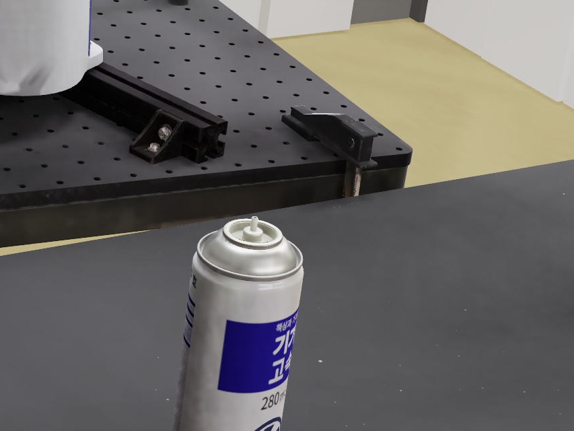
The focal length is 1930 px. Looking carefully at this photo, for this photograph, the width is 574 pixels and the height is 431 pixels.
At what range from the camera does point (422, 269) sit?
1.428 m

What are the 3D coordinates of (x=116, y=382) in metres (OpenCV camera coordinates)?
(-0.108, 0.106, 1.225)

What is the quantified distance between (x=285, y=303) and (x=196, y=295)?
4.8 centimetres

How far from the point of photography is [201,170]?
1486mm

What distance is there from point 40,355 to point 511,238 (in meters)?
0.423

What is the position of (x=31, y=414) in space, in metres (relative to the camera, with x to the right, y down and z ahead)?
(-0.156, 0.121, 1.179)

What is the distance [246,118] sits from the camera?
5.226 feet

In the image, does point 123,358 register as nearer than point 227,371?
No

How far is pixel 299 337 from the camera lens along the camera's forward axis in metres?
1.309

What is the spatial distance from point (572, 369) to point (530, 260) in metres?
0.162

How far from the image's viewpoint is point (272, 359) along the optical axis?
104.1cm

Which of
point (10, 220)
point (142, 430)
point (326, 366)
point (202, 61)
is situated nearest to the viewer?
point (142, 430)

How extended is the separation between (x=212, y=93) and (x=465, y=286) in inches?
13.05

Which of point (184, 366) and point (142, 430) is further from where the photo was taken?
point (142, 430)

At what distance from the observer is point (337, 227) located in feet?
4.830

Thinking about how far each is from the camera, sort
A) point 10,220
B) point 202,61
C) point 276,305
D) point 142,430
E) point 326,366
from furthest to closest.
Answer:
point 202,61 → point 10,220 → point 326,366 → point 142,430 → point 276,305

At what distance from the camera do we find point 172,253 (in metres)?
1.398

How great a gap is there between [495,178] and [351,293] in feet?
0.878

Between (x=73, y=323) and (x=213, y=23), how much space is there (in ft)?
1.857

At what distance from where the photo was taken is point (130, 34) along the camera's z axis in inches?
68.26

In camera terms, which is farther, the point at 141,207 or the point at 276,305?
the point at 141,207

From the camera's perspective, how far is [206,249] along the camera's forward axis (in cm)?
103.2

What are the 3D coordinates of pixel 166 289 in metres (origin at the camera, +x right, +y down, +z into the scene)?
(-0.084, 0.051, 1.347)
